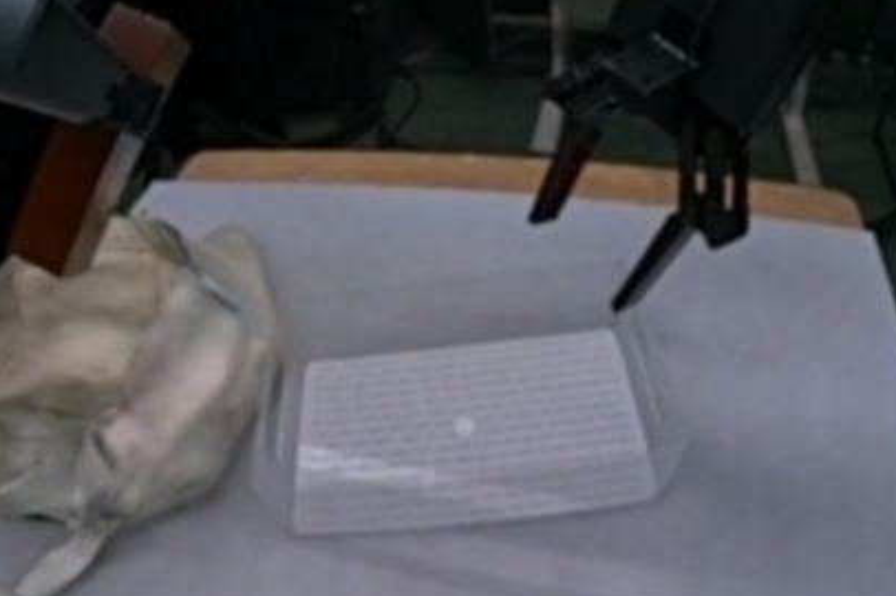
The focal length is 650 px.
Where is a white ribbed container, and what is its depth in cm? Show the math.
Position in the image: (566, 391)
Opposite edges: (446, 276), (476, 525)
Size in pixels = sqrt((476 - 446)^2 + (525 - 276)^2) = 251 px
Actual size ≈ 16.9 cm
Depth = focal length * actual size / size in pixels = 650 * 16.9 / 251 = 43.8 cm
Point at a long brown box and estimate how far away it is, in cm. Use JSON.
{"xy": [56, 226], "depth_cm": 38.6}
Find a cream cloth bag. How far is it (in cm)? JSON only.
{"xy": [155, 365], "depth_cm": 40.5}
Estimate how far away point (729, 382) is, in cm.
43.1
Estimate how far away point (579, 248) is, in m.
0.549
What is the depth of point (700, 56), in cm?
24.9
